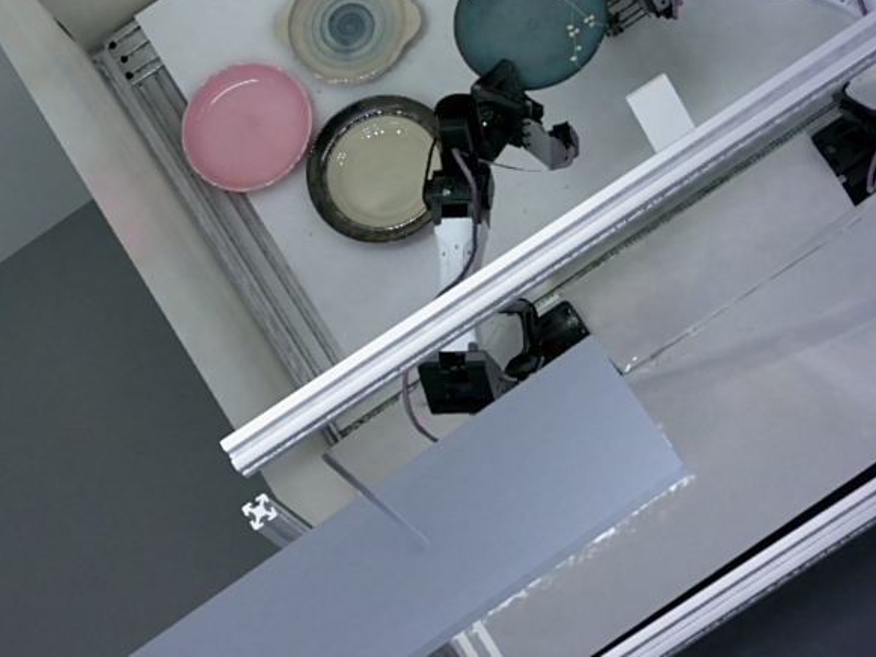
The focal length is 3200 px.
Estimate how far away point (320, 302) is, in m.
4.63
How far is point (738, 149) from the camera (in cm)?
350.9
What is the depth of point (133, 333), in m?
5.52
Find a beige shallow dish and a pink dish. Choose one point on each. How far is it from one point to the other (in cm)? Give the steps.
Beige shallow dish: pixel (346, 20), depth ≈ 473.9 cm
Pink dish: pixel (254, 149), depth ≈ 472.2 cm
Difference in the image plane ≈ 23.5 cm
Depth difference = 473.9 - 472.2 = 1.7 cm
Total distance = √(difference in the image plane² + depth difference²) = √(23.5² + 1.7²) = 23.6 cm
